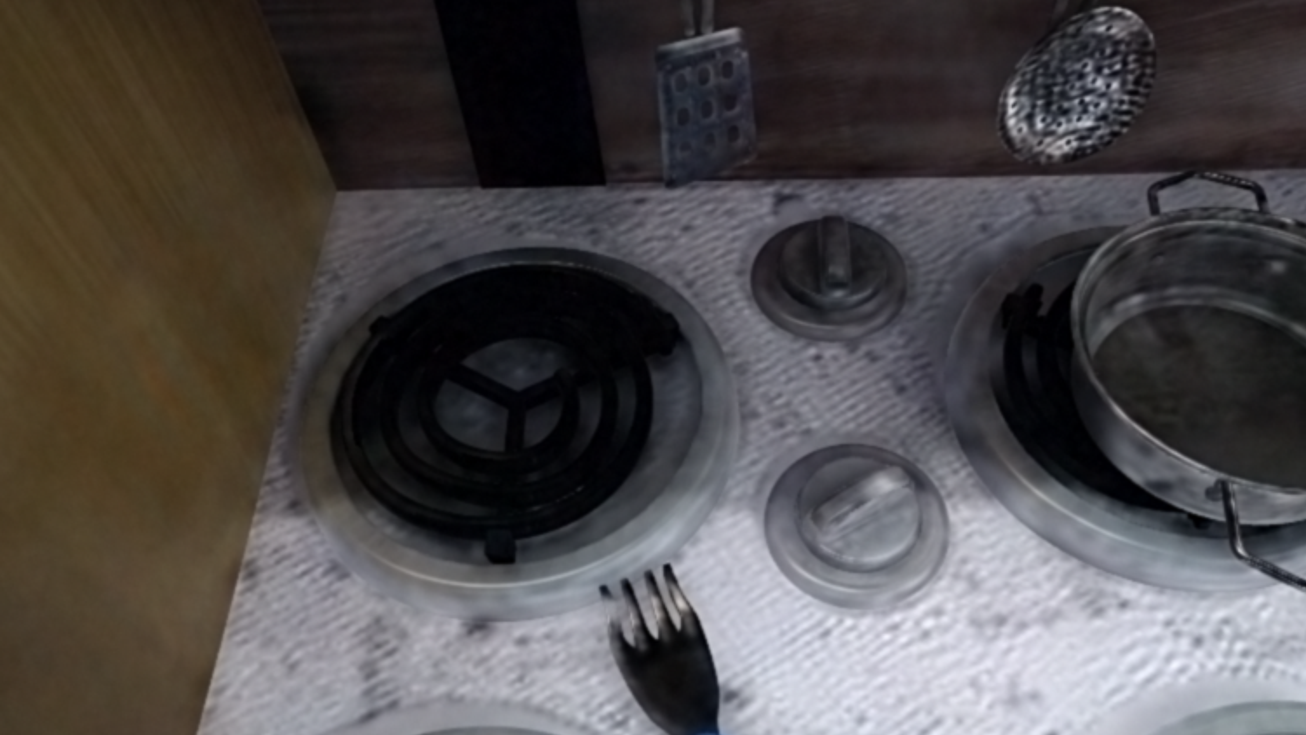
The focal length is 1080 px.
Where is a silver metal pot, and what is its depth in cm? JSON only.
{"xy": [1198, 378], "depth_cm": 32.0}
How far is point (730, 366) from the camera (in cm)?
35.1
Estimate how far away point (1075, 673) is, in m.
0.290
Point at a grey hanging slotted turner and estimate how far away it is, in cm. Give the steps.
Pixel: (690, 54)
Endpoints: (655, 60), (748, 53)
Size in pixels = √((748 − 655)² + (60 − 53)²) = 93 px
Real size ≈ 2.7 cm
Distance = focal length × real size ÷ size in pixels = 1080 × 2.7 ÷ 93 = 31.4 cm
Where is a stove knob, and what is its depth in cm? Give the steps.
Pixel: (850, 260)
Endpoints: (780, 263), (886, 263)
Size in pixels = 886 − 780 = 106 px
Real size ≈ 3.5 cm
Distance = focal length × real size ÷ size in pixels = 1080 × 3.5 ÷ 106 = 35.7 cm
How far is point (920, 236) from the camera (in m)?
0.383
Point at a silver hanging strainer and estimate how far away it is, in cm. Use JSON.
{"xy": [1096, 25], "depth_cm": 28.5}
